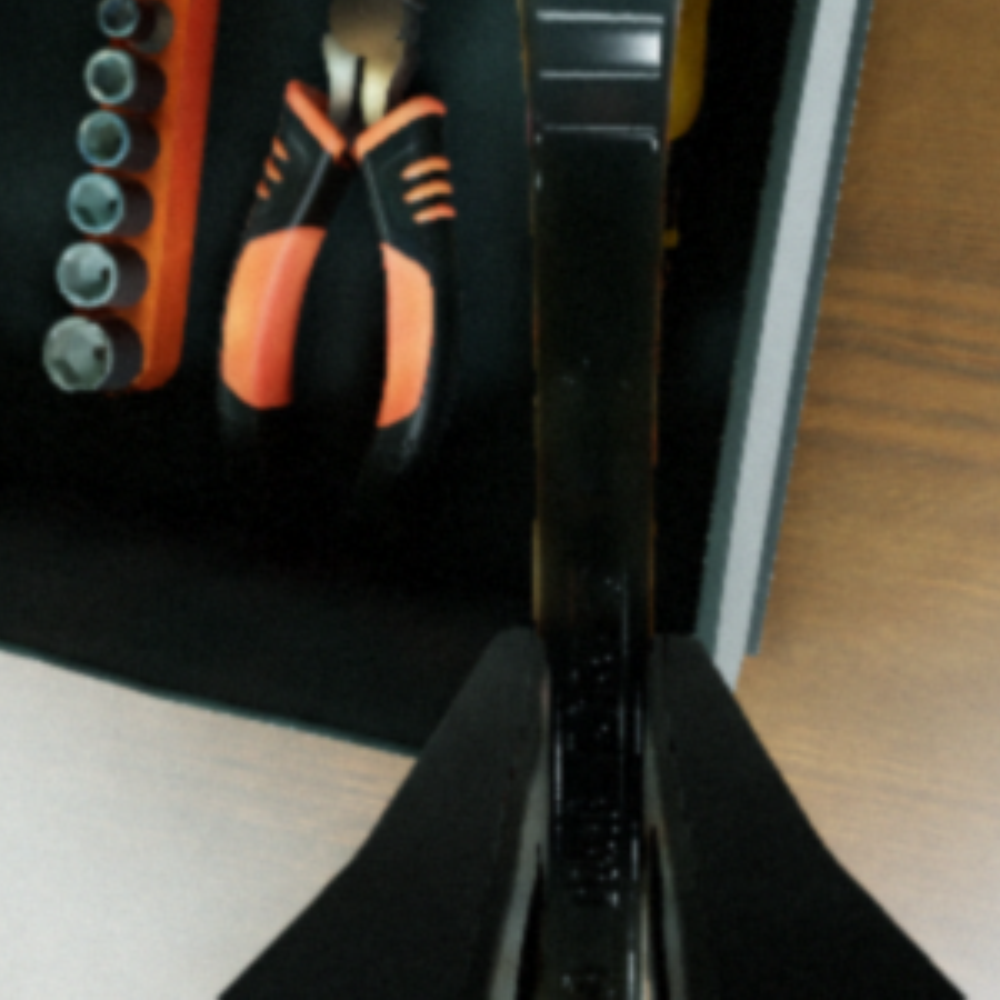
Q: left shift needed to align gripper with the steel socket at x=85, y=361? Return a boolean.
A: true
Q: how far ahead of the gripper tips is the steel socket at x=85, y=361 along its axis
[millimeters] Digits only.
A: 140
